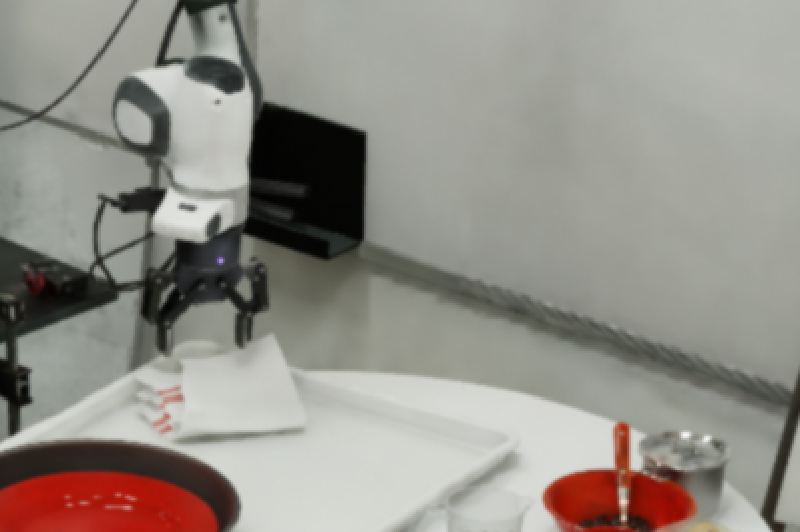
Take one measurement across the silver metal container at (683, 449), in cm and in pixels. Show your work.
Actual size ≈ 9.9 cm
Endpoints: (639, 449), (729, 449)
Size in pixels = 729 - 639 = 90 px
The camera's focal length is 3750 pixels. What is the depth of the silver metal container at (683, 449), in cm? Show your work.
Depth = focal length * actual size / size in pixels = 3750 * 9.9 / 90 = 412.5 cm
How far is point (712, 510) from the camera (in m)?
4.049
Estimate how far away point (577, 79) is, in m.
4.860
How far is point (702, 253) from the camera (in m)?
4.805
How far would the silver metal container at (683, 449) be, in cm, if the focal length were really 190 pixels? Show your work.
Depth = focal length * actual size / size in pixels = 190 * 9.9 / 90 = 20.9 cm
